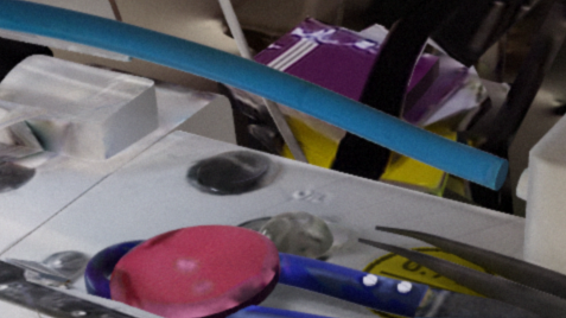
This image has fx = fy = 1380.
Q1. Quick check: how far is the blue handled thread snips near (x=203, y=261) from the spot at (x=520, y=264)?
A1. 0.074 metres

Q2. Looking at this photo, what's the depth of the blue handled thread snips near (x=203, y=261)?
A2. 0.325 metres

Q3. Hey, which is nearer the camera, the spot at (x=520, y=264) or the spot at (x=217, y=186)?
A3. The spot at (x=520, y=264)

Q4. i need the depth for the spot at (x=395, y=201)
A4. 0.367 metres

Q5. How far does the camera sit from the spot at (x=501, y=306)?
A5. 0.308 metres

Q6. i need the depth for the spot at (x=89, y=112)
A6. 0.396 metres

